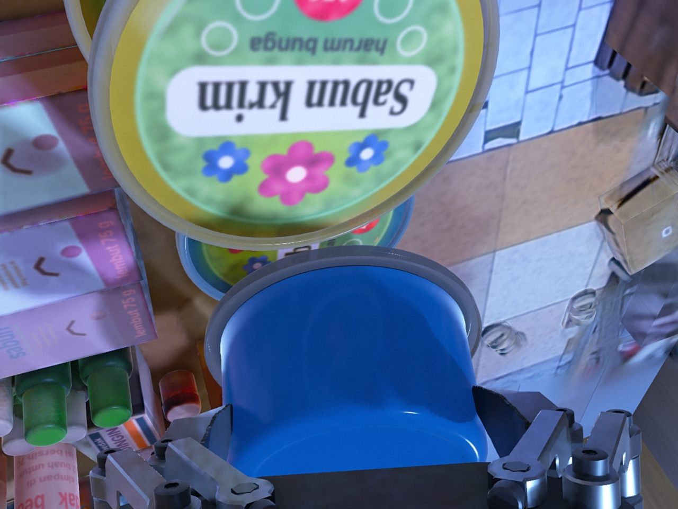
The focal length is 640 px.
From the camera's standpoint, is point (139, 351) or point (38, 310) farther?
point (139, 351)

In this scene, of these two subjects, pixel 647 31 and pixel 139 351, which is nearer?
pixel 139 351

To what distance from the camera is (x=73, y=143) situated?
23.8cm

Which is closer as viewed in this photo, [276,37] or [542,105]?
[276,37]

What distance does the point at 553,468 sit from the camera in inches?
5.67

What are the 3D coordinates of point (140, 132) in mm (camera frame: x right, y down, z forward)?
(-52, -32, 170)

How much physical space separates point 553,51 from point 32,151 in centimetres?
143.0

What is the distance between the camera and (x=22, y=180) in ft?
0.793

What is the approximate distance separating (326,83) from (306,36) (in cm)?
1.6

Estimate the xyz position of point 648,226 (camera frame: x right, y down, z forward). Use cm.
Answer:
(90.8, -8.3, 189.2)

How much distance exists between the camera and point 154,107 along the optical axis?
0.166 m

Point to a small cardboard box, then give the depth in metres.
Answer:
(643, 224), 1.877 metres

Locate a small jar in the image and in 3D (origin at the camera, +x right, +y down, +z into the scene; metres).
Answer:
(176, 387), at (-0.113, 0.093, 0.449)

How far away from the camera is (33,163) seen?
0.781ft

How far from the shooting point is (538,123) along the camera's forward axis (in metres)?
1.613

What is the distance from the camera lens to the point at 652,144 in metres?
1.822

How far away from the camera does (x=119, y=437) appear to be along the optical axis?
0.392 m

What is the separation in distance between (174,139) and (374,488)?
104 millimetres
